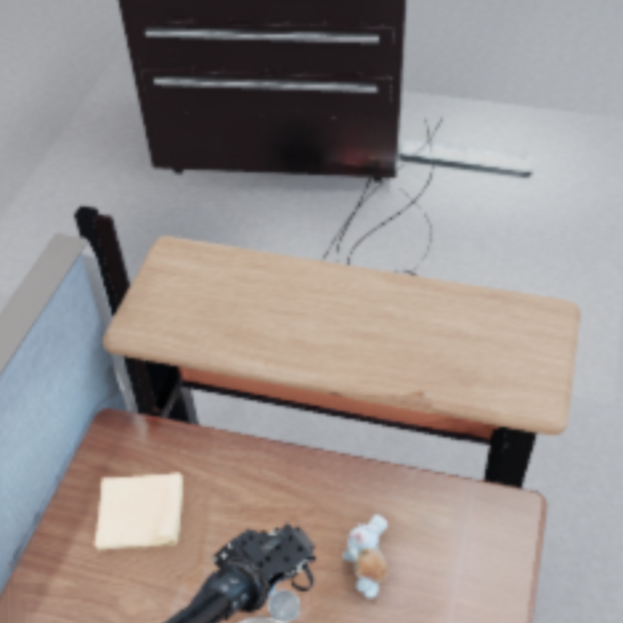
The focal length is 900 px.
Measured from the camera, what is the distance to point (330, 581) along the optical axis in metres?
1.07

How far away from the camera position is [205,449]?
1218 mm

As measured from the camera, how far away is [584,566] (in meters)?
1.76

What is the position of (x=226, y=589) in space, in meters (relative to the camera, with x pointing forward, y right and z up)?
(0.732, -0.071, -0.232)

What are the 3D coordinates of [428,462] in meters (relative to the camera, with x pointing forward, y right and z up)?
(1.941, 0.254, -0.331)

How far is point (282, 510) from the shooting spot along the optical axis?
1148mm

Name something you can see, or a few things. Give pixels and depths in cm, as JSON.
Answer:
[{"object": "yellow cloth", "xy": [152, 507], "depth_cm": 115.0}]

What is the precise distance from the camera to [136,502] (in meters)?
1.16

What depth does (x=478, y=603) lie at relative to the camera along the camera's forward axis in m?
1.05

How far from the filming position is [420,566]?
1.09 meters

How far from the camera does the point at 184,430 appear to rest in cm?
124.1
